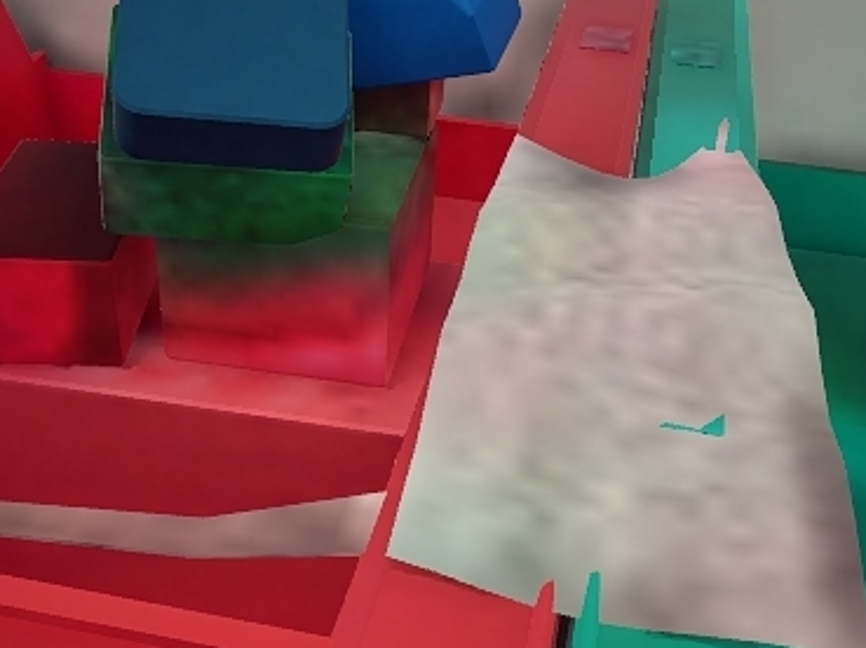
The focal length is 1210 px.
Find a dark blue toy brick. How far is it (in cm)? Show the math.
Location: (235, 76)
Endpoints: (103, 93), (351, 108)
Span in pixels = √((351 - 103)² + (108 - 93)²) = 248 px
True span ≈ 2.6 cm
Distance = focal length × true span / span in pixels = 1210 × 2.6 / 248 = 12.7 cm
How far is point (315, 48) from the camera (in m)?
0.122
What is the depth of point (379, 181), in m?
0.141
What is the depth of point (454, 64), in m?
0.138
